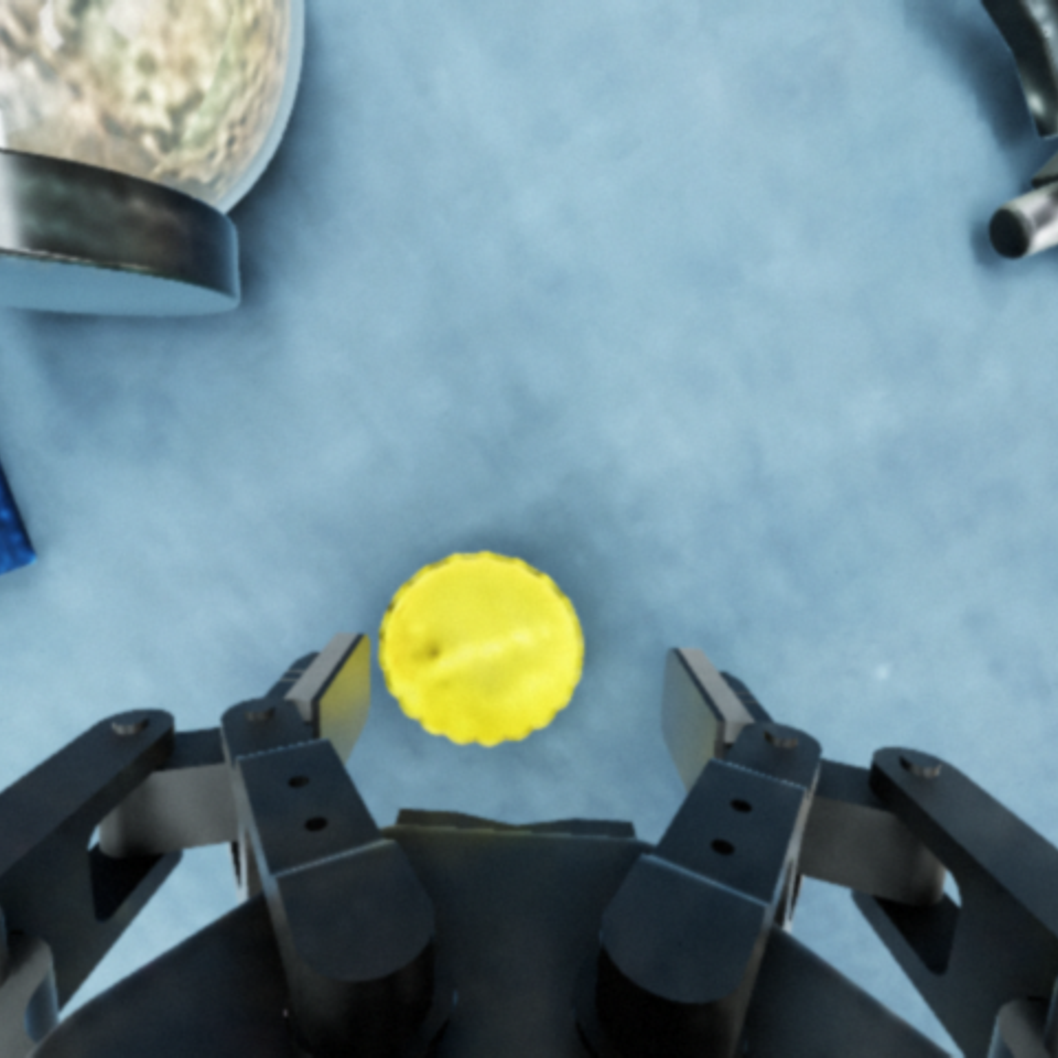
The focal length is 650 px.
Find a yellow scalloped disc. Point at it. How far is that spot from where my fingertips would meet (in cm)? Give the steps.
Where the fingertips would meet: pixel (515, 679), depth ≈ 15.2 cm
Yellow scalloped disc: pixel (474, 679), depth ≈ 17.0 cm
Ahead = object depth - fingertip depth = 17.0 - 15.2 = 1.8 cm
Right of the fingertips ≈ -1.0 cm
Down from the fingertips ≈ 0.5 cm
Total distance = sqrt(ahead^2 + right^2 + down^2) = sqrt(1.8^2 + (-1.0)^2 + 0.5^2) = 2.1 cm
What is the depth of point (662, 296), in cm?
15.3
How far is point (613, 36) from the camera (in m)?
0.142
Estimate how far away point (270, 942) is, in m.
0.064
